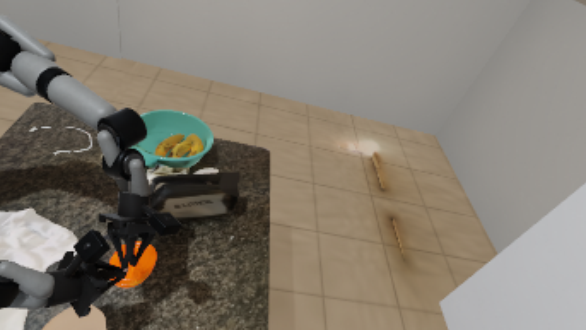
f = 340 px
1. How far does the point at (175,168) lie from the point of view of this shot? Round it.
103 cm
2. What's farther from the viewpoint: the point at (207,178) or the point at (171,117)?
The point at (171,117)
3. Looking at this photo, what's the depth of the point at (55,235)? Round it.
78 cm
4. How far away does the point at (12,300) sit from the point where this was shot? Round it.
46 cm
5. Estimate the distance from the camera to the point at (110,163). Round it.
58 cm
6. Is the gap between the camera and the point at (144,233) smaller than 100 cm? Write 1 for yes and 0 for no.
1
7. how far apart the point at (175,168) and the point at (144,233)
Round it.
43 cm
8. Please determine how far apart the point at (12,300) and the point at (110,163) are. Round it.
25 cm
